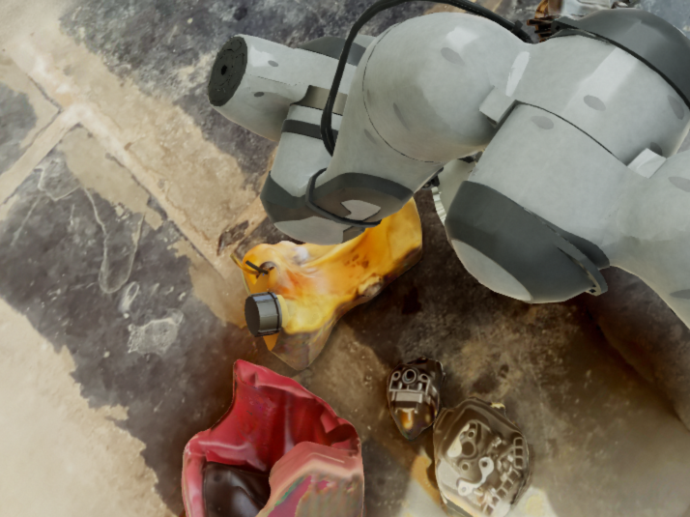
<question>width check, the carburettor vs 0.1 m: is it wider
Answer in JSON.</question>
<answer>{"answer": false}</answer>
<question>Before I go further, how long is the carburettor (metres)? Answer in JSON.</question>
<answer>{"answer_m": 0.09}</answer>
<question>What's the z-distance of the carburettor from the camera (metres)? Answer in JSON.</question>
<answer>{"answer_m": 1.70}</answer>
